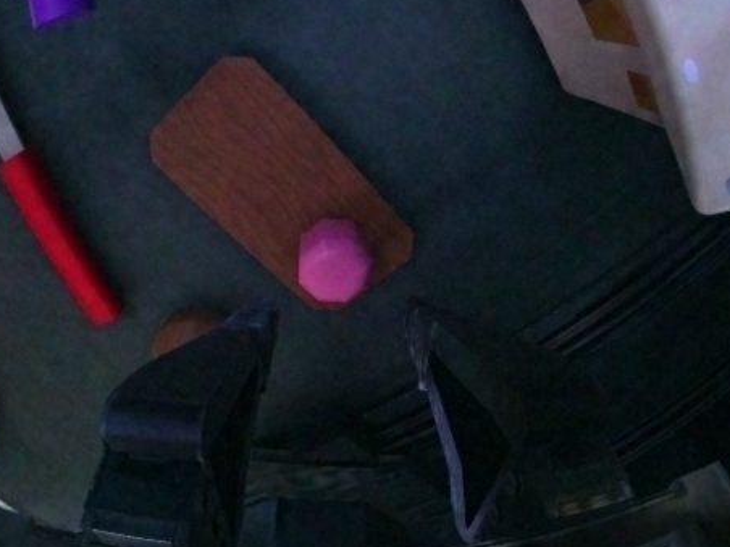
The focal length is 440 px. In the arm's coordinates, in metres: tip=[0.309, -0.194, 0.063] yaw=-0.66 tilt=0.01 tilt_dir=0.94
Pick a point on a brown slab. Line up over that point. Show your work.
Brown slab: at (280, 192)
Where the gripper would land: (336, 281)
Error right in the image ≈ -0.021 m
Error up in the image ≈ 0.024 m
Image right, in the arm's axes = (cos(yaw), sin(yaw)) = (cos(-0.66), sin(-0.66)) = (0.790, -0.613)
Image up, in the arm's axes = (-sin(yaw), cos(yaw)) = (0.613, 0.790)
Move = error right * image right + error up * image up = -0.021 * (0.790, -0.613) + 0.024 * (0.613, 0.790) = (-0.002, 0.032) m
Target = tip + move = (0.309, -0.194) + (-0.002, 0.032) = (0.307, -0.162) m
Length of the move = sqrt((-0.002)^2 + 0.032^2) = 0.032 m
Already lined up (within 0.02 m)? 0.032 >= 0.02, so no
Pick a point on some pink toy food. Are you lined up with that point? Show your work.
Pink toy food: at (346, 250)
Where the gripper would land: (336, 281)
Error right in the image ≈ 0.003 m
Error up in the image ≈ 0.012 m
Image right, in the arm's axes = (cos(yaw), sin(yaw)) = (cos(-0.66), sin(-0.66)) = (0.790, -0.613)
Image up, in the arm's axes = (-sin(yaw), cos(yaw)) = (0.613, 0.790)
Move = error right * image right + error up * image up = 0.003 * (0.790, -0.613) + 0.012 * (0.613, 0.790) = (0.010, 0.008) m
Target = tip + move = (0.309, -0.194) + (0.010, 0.008) = (0.319, -0.186) m
Length of the move = sqrt(0.010^2 + 0.008^2) = 0.013 m
Lined up (within 0.02 m)? 0.013 < 0.02, so yes
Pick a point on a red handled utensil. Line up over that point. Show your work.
Red handled utensil: at (105, 296)
Where the gripper would land: (336, 281)
Error right in the image ≈ -0.102 m
Error up in the image ≈ -0.021 m
Image right, in the arm's axes = (cos(yaw), sin(yaw)) = (cos(-0.66), sin(-0.66)) = (0.790, -0.613)
Image up, in the arm's axes = (-sin(yaw), cos(yaw)) = (0.613, 0.790)
Move = error right * image right + error up * image up = -0.102 * (0.790, -0.613) + (-0.021) * (0.613, 0.790) = (-0.093, 0.046) m
Target = tip + move = (0.309, -0.194) + (-0.093, 0.046) = (0.216, -0.148) m
Length of the move = sqrt((-0.093)^2 + 0.046^2) = 0.104 m
Already lined up (within 0.02 m)? 0.104 >= 0.02, so no
